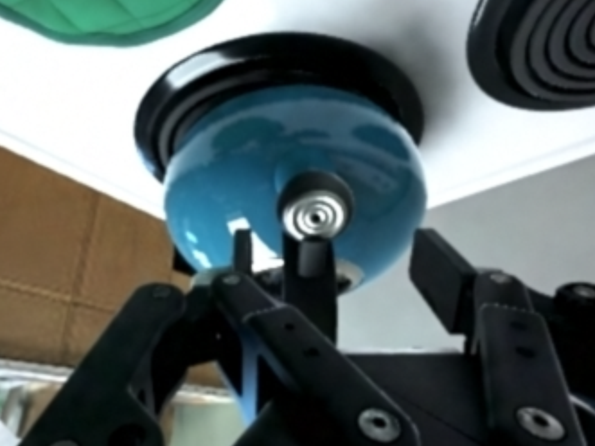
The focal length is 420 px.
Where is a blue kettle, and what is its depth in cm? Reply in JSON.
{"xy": [301, 164], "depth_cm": 22.5}
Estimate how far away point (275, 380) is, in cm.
9.5
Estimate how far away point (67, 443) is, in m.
0.066
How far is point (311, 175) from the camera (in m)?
0.199
